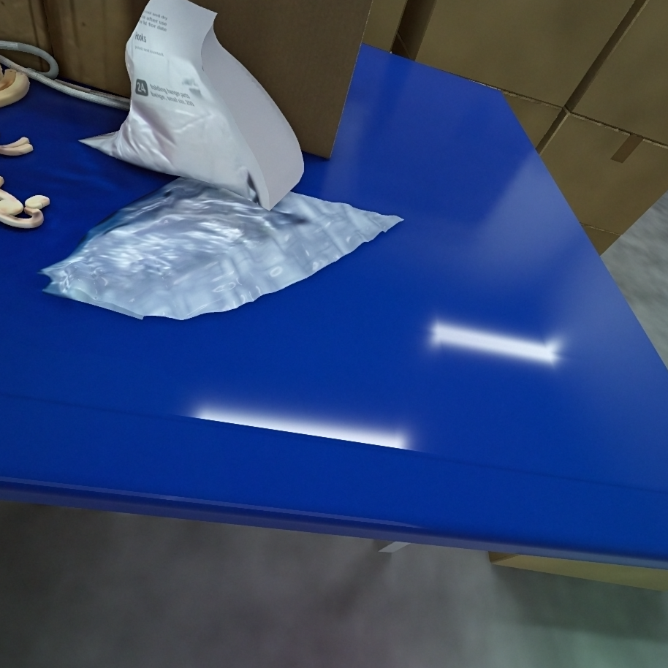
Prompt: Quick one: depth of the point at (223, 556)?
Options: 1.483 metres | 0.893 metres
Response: 0.893 metres

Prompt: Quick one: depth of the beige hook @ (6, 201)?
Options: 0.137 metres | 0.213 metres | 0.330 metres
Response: 0.330 metres

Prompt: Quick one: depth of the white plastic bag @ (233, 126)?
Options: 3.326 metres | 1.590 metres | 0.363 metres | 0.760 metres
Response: 0.363 metres

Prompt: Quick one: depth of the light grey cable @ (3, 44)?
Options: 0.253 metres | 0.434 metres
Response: 0.434 metres

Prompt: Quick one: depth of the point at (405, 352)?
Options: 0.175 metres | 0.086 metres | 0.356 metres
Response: 0.356 metres

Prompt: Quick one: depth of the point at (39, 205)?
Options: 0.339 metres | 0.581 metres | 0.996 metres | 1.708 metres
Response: 0.339 metres

